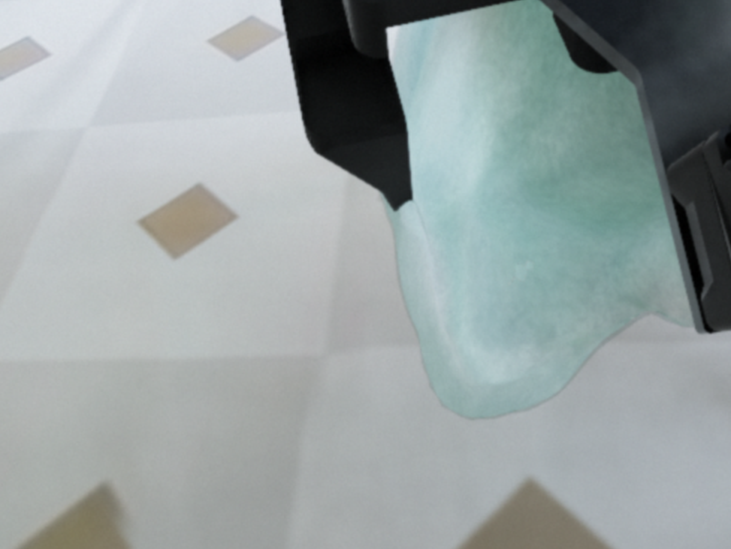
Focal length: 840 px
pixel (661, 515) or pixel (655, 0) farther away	Pixel (661, 515)
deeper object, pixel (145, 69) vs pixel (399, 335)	Pixel (145, 69)
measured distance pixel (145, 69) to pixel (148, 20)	7.1 cm
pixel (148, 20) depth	60.8 cm
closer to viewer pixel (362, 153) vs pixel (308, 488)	Pixel (362, 153)
